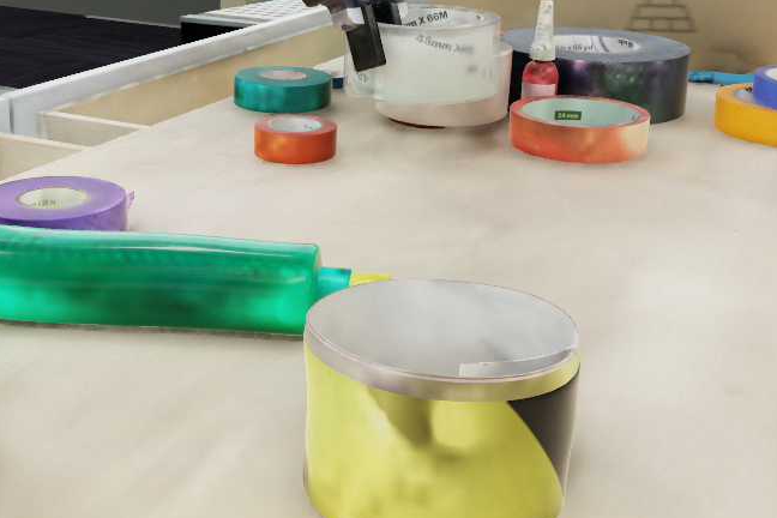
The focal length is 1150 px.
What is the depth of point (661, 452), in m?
0.393
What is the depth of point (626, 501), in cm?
36.3
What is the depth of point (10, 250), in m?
0.469
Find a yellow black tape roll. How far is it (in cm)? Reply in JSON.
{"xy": [475, 419], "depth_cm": 31.9}
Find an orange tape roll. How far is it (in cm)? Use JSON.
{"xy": [748, 118], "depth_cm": 80.4}
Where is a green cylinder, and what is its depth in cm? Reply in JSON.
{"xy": [173, 290], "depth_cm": 46.0}
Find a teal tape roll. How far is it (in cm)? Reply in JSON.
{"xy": [271, 94], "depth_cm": 82.9}
